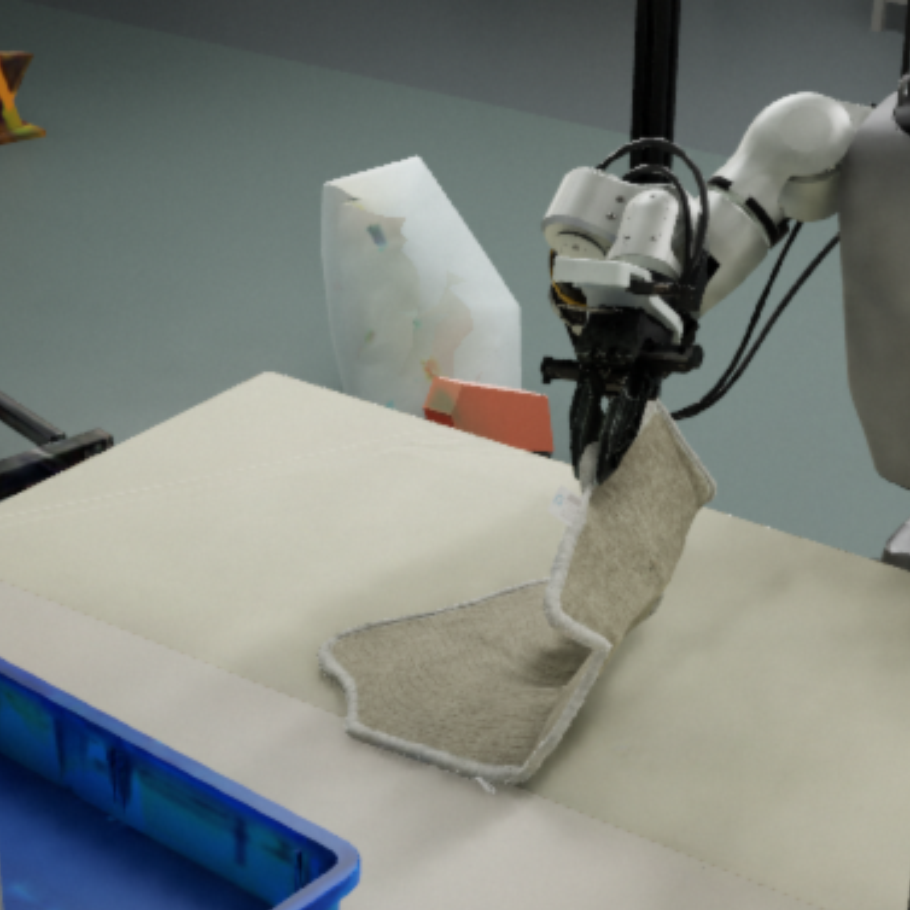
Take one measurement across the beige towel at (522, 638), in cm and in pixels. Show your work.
Physical span ≈ 28.0 cm
Opposite edges: (376, 748), (716, 493)
Span in the image = √((716 - 376)² + (748 - 493)²) = 425 px
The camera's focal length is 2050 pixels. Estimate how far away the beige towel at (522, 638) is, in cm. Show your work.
Distance from the camera = focal length × physical span / span in the image = 2050 × 28.0 / 425 = 135.1 cm
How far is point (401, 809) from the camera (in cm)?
126.3
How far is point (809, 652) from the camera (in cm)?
144.1
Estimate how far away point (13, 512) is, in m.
1.58
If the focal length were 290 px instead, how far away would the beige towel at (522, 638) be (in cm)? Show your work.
Distance from the camera = focal length × physical span / span in the image = 290 × 28.0 / 425 = 19.1 cm
